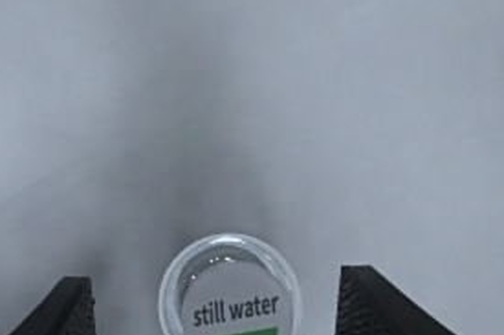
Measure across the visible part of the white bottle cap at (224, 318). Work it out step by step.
Physical size ~ 3.0 cm
Edge pixels: (181, 318), (292, 318)
Apparent size = 292 - 181 = 111 px
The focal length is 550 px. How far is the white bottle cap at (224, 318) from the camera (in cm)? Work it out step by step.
Distance from the camera = focal length * physical size / apparent size = 550 * 3.0 / 111 = 14.9 cm
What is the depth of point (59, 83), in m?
0.348
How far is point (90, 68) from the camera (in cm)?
34.8
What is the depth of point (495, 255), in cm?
32.8
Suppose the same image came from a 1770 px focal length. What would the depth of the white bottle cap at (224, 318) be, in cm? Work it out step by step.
Distance from the camera = focal length * physical size / apparent size = 1770 * 3.0 / 111 = 47.8 cm
